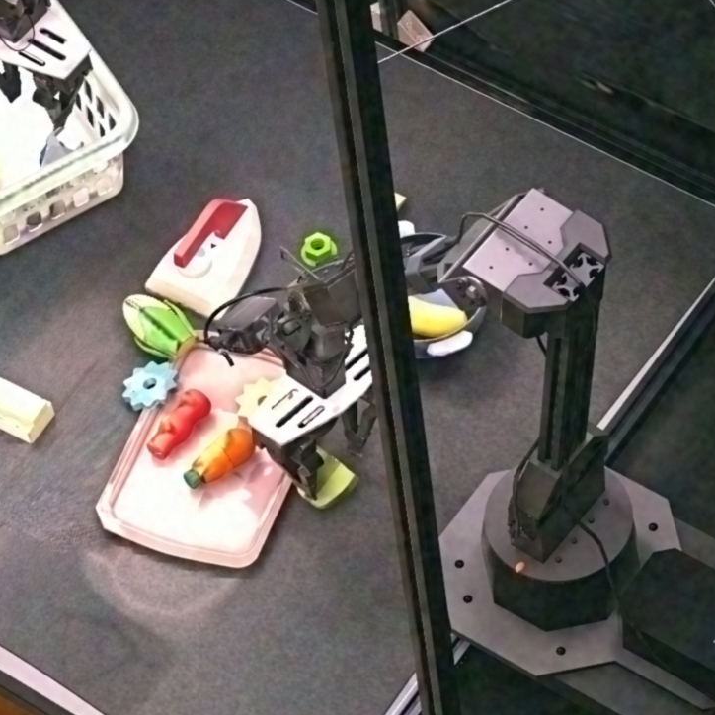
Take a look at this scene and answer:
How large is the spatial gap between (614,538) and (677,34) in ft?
1.587

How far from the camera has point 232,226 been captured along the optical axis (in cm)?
300.6

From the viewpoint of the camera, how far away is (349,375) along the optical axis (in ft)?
9.075

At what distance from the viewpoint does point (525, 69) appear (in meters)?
3.075

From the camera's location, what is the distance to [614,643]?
106.31 inches

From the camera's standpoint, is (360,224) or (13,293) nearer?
(360,224)

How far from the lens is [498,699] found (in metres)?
2.736

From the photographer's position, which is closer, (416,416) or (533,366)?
(416,416)

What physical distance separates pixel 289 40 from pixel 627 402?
546 mm

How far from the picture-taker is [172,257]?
2.996m

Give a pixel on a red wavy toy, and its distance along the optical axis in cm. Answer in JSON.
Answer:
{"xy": [176, 433], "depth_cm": 288.7}

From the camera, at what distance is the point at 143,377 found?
2.940 meters

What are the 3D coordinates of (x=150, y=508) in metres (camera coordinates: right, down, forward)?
(-0.183, 0.133, 2.871)

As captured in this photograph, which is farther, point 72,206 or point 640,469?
point 72,206

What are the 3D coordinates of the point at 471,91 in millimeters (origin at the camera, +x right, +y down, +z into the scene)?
(109, -253, 3104)

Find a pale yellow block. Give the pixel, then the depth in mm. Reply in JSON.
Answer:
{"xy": [28, 412], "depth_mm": 2907}

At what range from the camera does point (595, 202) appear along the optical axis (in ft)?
9.892

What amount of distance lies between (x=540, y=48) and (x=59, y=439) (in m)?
0.576

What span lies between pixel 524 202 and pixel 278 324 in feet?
1.189

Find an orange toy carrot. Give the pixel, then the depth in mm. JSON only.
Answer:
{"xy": [223, 449], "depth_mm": 2862}
